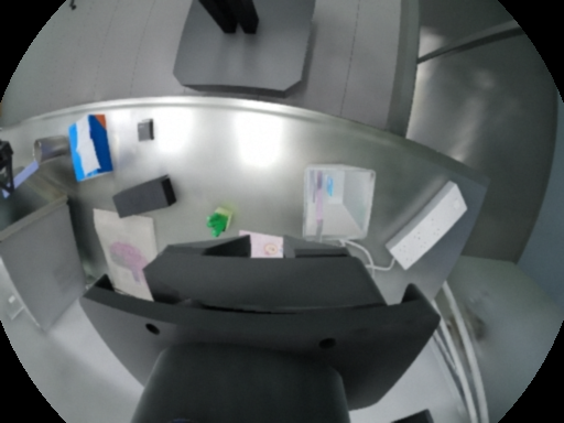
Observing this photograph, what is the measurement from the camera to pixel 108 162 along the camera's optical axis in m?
0.340

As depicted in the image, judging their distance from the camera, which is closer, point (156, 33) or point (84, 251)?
point (84, 251)

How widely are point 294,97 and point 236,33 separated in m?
0.460

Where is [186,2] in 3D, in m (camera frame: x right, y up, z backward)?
(-0.608, 1.333, -0.741)

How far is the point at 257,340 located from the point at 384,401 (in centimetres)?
65.8

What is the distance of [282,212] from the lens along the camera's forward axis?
0.379 metres

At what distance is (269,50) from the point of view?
698 mm

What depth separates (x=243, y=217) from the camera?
387mm

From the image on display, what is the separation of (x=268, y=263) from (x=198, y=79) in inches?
39.03

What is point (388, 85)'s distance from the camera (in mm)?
925

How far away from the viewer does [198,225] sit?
398mm

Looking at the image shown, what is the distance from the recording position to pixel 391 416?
301 mm

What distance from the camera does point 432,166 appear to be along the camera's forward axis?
0.329 metres

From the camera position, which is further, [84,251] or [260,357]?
[84,251]

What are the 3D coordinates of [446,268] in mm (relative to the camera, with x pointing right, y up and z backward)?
(436, -150, -416)

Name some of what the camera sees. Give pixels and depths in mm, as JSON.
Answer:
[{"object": "blue tissue pack", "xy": [86, 129], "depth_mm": 267}, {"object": "white power strip", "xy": [415, 236], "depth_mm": 353}, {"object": "metal cup", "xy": [56, 149], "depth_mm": 294}, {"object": "black glasses case", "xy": [151, 191], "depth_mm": 339}, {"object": "green toy cactus", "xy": [225, 217], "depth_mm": 356}]

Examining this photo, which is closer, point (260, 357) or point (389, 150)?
point (260, 357)

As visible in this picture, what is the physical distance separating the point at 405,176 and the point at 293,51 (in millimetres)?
730
